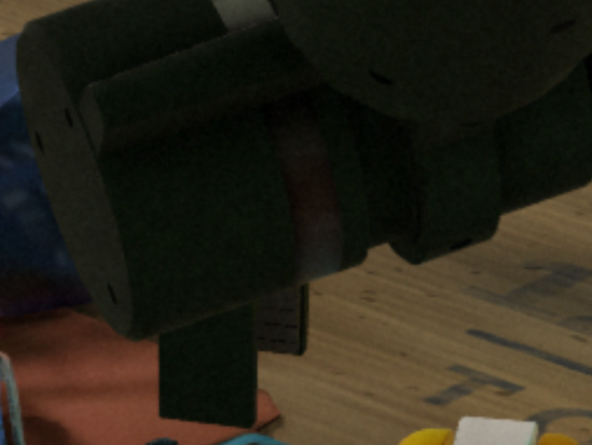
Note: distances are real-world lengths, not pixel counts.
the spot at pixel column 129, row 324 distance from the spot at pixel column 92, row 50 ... 0.06 meters.
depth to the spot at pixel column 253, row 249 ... 1.45 meters.
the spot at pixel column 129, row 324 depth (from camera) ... 1.46 meters.
